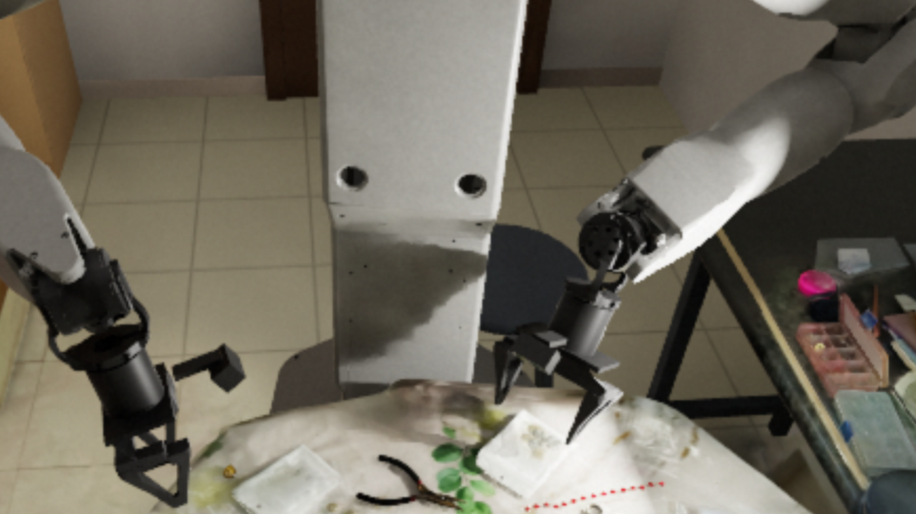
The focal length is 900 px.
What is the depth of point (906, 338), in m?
1.187
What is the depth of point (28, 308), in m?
2.321
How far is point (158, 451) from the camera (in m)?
0.807
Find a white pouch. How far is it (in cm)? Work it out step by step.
Pixel: (308, 472)
Endpoints: (248, 511), (324, 461)
Apparent size = sqrt((324 - 248)^2 + (511 - 461)^2) = 91 px
Actual size: about 10.4 cm
Distance from the camera = focal length * actual size / apparent size = 900 * 10.4 / 91 = 102.9 cm
